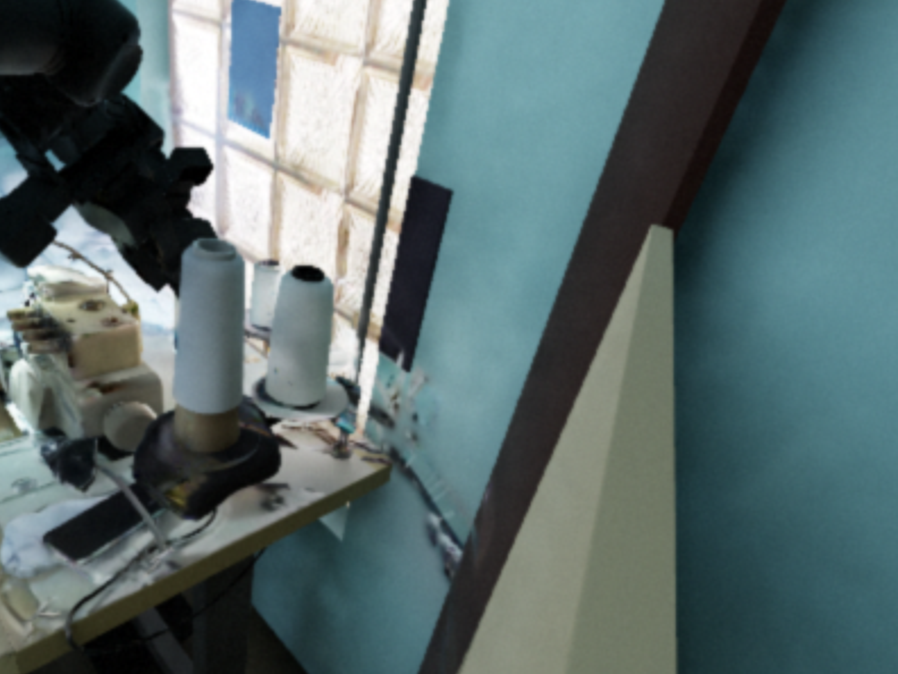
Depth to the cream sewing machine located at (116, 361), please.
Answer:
736 mm.
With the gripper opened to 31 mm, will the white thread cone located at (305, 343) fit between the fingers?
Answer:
No.
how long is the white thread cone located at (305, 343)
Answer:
177 mm.
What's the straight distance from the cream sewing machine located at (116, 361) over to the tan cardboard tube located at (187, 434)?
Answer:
252 mm.
